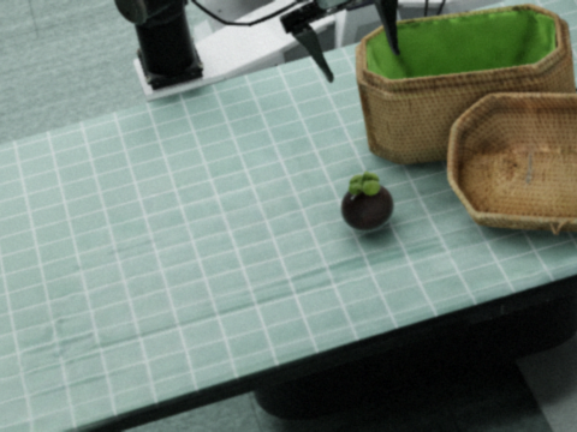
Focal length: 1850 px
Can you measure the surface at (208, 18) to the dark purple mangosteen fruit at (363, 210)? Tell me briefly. Best guess: 0.8 meters.
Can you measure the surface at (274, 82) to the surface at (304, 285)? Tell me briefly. Best guess: 0.4 meters.
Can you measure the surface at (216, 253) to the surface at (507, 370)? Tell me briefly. Best guess: 1.0 meters.
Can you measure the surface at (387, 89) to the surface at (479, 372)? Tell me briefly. Best guess: 1.0 meters.
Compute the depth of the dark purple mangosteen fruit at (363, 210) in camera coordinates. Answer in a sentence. The depth is 2.2 meters.
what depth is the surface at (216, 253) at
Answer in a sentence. The surface at (216, 253) sits about 2.2 meters away.
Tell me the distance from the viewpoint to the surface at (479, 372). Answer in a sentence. I'd estimate 3.1 meters.
